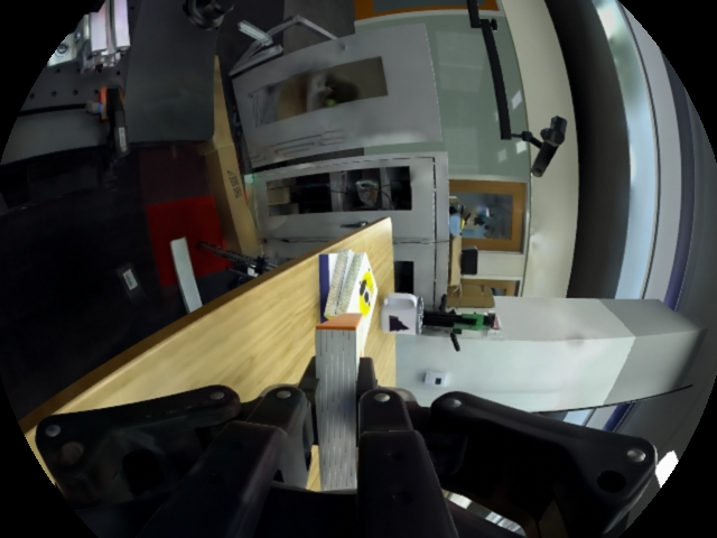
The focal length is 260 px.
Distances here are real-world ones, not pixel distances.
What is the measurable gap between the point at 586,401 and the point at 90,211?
100.24 inches

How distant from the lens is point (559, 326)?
105.8 cm

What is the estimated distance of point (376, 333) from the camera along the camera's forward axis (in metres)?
0.559

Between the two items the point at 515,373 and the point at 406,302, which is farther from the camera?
the point at 515,373

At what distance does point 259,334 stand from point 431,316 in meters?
0.848

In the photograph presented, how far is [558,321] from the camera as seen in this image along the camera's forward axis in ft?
3.641

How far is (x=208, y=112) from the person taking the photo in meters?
0.282

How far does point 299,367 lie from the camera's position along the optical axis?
259mm

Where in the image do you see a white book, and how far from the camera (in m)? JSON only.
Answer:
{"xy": [327, 265], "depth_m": 0.295}

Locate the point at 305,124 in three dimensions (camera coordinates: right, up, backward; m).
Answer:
(-0.259, 0.701, -1.102)

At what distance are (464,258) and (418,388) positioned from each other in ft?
2.432

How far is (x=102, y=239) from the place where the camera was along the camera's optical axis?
57.9cm

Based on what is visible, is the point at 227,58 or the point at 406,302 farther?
the point at 227,58

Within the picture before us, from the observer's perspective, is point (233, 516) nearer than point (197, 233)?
Yes

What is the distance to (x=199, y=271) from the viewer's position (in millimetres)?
1049

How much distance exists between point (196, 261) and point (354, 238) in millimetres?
964

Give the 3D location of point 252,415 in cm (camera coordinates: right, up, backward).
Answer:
(-2.5, -3.4, -5.0)

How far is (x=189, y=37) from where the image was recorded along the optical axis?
20.2 cm

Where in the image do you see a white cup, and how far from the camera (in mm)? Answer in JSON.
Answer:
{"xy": [394, 313], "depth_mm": 549}
